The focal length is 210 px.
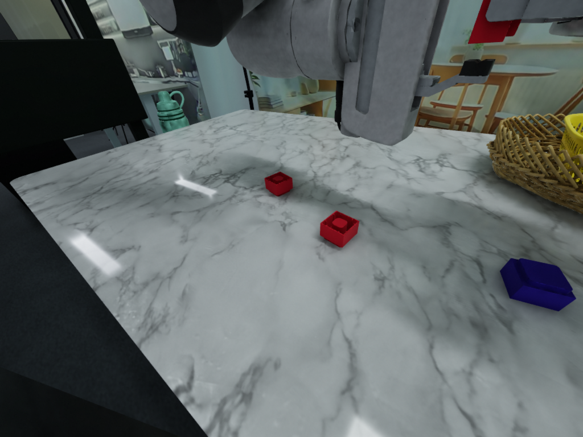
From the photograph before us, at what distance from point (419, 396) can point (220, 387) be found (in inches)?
5.23

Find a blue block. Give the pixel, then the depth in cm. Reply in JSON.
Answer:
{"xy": [524, 284], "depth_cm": 17.5}

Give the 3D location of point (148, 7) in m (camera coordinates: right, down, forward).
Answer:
(-0.117, -0.173, 0.175)

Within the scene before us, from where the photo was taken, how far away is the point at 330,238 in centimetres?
24.5

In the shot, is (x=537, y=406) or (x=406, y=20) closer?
(x=537, y=406)

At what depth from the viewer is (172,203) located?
0.341m

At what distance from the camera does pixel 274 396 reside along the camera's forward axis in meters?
0.143

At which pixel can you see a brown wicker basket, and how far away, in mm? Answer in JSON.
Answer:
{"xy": [530, 176], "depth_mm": 284}

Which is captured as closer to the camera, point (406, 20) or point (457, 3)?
point (406, 20)

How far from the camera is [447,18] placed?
0.640 meters

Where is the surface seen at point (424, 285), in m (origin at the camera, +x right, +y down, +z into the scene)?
(0.125, 0.063, 0.201)

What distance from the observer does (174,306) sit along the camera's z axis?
199mm

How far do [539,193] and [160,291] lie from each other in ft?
1.581

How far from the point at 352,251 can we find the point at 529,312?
148 millimetres

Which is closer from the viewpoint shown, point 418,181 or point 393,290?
point 393,290

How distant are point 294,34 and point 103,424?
0.481 metres

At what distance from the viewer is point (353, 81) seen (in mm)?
220

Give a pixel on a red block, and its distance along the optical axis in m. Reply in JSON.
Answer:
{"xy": [280, 184], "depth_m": 0.324}

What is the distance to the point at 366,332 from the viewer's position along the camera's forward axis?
171mm

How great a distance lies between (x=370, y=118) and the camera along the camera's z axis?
226 millimetres
